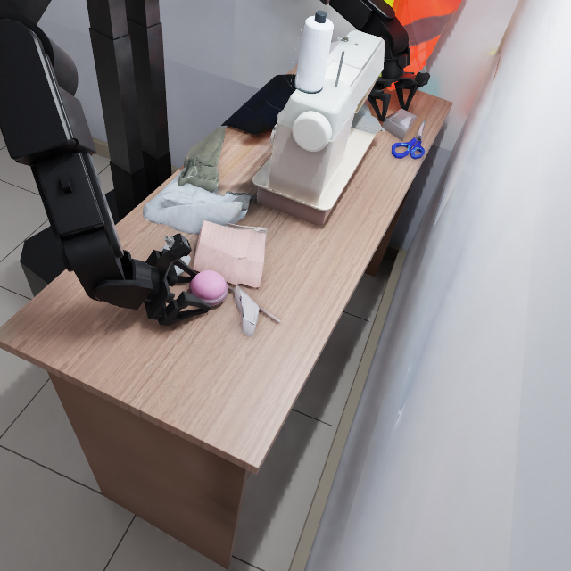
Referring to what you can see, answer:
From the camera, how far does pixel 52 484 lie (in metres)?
1.35

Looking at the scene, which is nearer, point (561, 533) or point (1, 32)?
point (561, 533)

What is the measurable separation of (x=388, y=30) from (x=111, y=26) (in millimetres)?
633

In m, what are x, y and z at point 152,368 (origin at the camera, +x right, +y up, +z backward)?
(-0.208, -0.130, -0.782)

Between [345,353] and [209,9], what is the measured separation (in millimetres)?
1233

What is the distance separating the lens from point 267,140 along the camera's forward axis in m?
1.22

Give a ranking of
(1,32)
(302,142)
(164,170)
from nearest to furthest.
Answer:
(1,32) → (302,142) → (164,170)

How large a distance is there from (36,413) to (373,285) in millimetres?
1242

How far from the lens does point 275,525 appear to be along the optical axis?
1.35 meters

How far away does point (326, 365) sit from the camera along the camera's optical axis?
1701mm

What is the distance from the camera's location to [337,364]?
170.9 centimetres

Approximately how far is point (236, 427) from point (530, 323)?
505mm

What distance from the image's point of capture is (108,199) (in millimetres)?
1744

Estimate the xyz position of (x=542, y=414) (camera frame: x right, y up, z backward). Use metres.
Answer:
(0.134, -0.067, -0.260)

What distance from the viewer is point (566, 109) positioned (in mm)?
442

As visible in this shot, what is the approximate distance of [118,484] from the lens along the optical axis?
1182 millimetres

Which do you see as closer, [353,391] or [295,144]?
[295,144]
